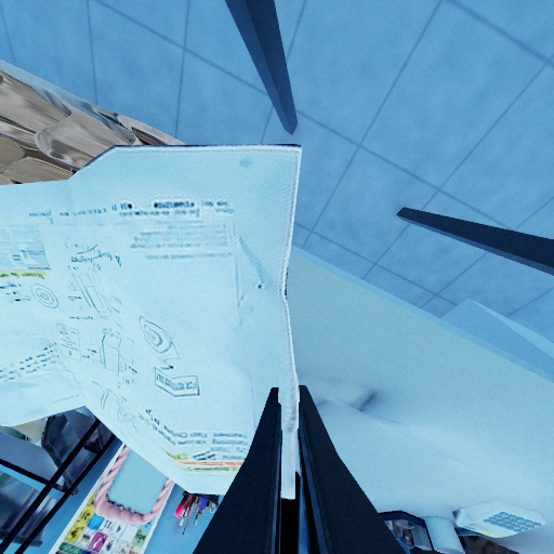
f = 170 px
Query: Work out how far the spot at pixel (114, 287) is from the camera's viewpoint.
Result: 92 mm
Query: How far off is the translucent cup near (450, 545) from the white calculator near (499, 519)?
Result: 161 mm
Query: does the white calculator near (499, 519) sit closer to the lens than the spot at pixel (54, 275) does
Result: No
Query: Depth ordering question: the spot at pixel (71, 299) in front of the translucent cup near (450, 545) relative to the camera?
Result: Yes
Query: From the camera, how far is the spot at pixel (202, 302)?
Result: 73 mm
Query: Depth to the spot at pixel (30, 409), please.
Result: 168 mm
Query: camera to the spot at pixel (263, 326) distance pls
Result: 75 mm
